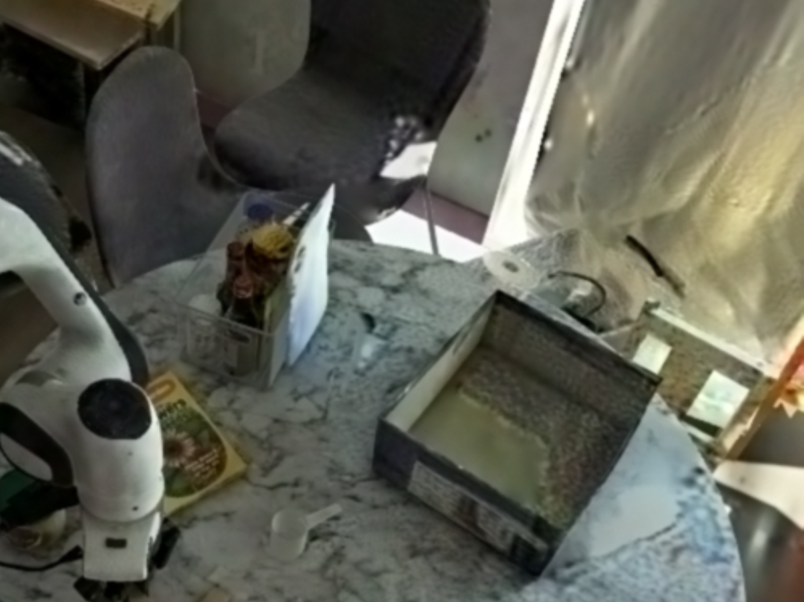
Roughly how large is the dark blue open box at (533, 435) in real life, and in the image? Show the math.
Physical size ≈ 29.8 cm
Opposite edges: (425, 366), (605, 482)
Size in the image = sqrt((605 - 425)^2 + (482 - 366)^2) = 214 px
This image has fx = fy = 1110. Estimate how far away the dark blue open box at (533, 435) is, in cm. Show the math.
Distance = focal length * physical size / size in the image = 1110 * 29.8 / 214 = 154.6 cm
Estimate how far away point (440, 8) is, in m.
2.340
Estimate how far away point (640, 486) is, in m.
1.532
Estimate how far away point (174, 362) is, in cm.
161.2
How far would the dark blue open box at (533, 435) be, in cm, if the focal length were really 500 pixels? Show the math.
Distance = focal length * physical size / size in the image = 500 * 29.8 / 214 = 69.6 cm
